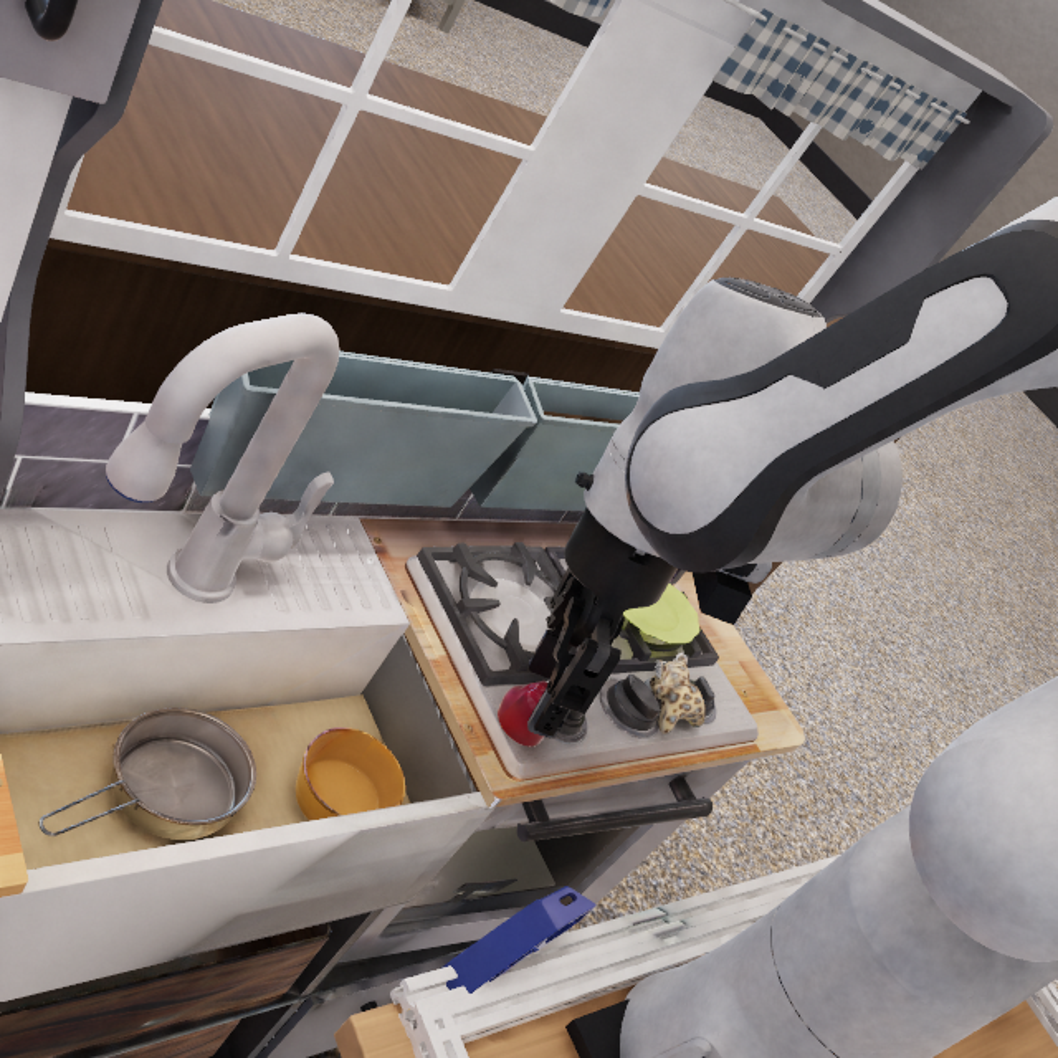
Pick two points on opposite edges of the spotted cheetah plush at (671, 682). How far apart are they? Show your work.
Actual size ≈ 5.1 cm
Edge pixels: (665, 661), (682, 719)
Apparent size = √((682 − 665)² + (719 − 661)²) = 60 px
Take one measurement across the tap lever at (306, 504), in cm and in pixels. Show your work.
Actual size ≈ 6.7 cm
Edge pixels: (263, 543), (333, 481)
Apparent size = √((333 − 263)² + (543 − 481)²) = 94 px
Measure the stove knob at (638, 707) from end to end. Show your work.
Actual size ≈ 4.5 cm
Edge pixels: (615, 684), (654, 723)
Apparent size = √((654 − 615)² + (723 − 684)²) = 55 px
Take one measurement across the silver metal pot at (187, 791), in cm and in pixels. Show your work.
Actual size ≈ 8.5 cm
Edge pixels: (146, 831), (149, 711)
Apparent size = √((149 − 146)² + (831 − 711)²) = 120 px
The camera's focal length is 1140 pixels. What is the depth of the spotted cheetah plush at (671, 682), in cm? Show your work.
Depth = focal length × actual size / apparent size = 1140 × 5.1 / 60 = 96.9 cm
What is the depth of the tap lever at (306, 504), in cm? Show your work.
Depth = focal length × actual size / apparent size = 1140 × 6.7 / 94 = 81.3 cm
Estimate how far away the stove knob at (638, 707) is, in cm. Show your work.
Depth = focal length × actual size / apparent size = 1140 × 4.5 / 55 = 93.3 cm
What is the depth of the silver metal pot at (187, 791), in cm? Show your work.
Depth = focal length × actual size / apparent size = 1140 × 8.5 / 120 = 80.8 cm
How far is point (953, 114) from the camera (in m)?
0.890
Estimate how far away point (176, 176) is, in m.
0.897
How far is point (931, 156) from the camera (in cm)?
92.2
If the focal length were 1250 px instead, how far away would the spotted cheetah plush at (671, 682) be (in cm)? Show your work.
Depth = focal length × actual size / apparent size = 1250 × 5.1 / 60 = 106.2 cm
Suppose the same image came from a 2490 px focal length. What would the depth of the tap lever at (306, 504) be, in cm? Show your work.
Depth = focal length × actual size / apparent size = 2490 × 6.7 / 94 = 177.5 cm
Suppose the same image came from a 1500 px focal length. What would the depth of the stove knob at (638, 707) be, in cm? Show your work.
Depth = focal length × actual size / apparent size = 1500 × 4.5 / 55 = 122.7 cm
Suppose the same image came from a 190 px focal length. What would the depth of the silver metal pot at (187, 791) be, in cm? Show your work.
Depth = focal length × actual size / apparent size = 190 × 8.5 / 120 = 13.5 cm
